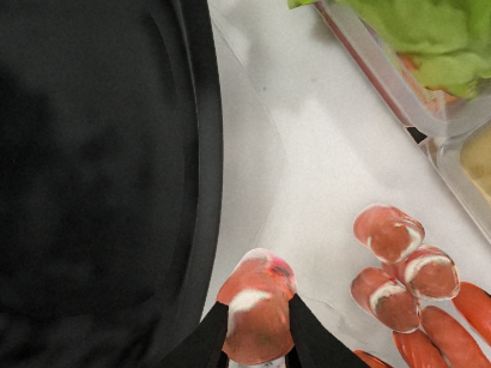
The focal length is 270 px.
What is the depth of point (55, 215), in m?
0.197
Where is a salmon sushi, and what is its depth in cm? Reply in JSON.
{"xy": [261, 342], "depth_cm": 9.4}
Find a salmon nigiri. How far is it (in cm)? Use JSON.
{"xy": [418, 350], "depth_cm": 18.8}
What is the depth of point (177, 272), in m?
0.202
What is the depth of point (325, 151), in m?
0.184
